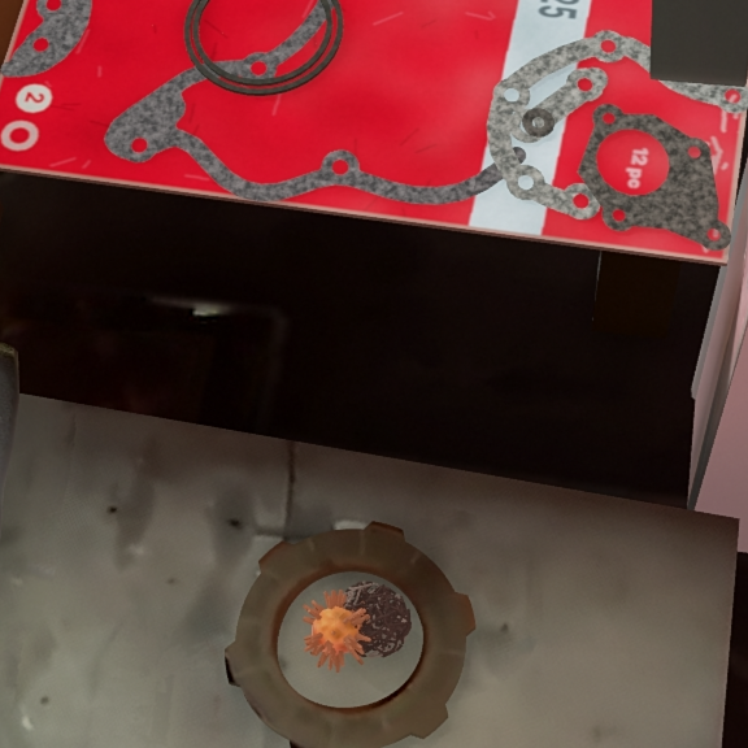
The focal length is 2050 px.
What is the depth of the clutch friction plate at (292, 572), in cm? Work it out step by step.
Real size: about 9.2 cm
Edges: (242, 605), (460, 674)
Size in pixels = sqrt((460 - 242)^2 + (674 - 605)^2) = 229 px
Distance from the camera = focal length * real size / size in pixels = 2050 * 9.2 / 229 = 82.4 cm
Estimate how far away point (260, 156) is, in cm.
81.9
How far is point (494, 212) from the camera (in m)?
0.797
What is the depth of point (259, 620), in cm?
82.7
